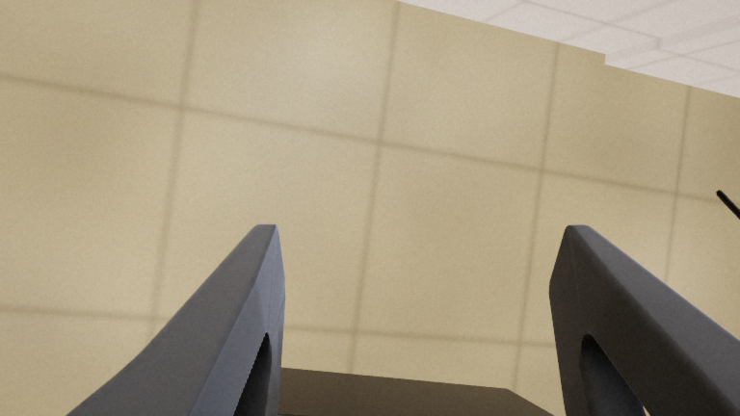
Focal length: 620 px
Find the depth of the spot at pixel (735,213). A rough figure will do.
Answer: about 115 cm
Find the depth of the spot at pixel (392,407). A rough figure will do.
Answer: about 79 cm
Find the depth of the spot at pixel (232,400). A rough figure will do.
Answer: about 6 cm
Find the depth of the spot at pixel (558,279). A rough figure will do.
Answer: about 9 cm
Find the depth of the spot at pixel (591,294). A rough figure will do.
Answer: about 8 cm
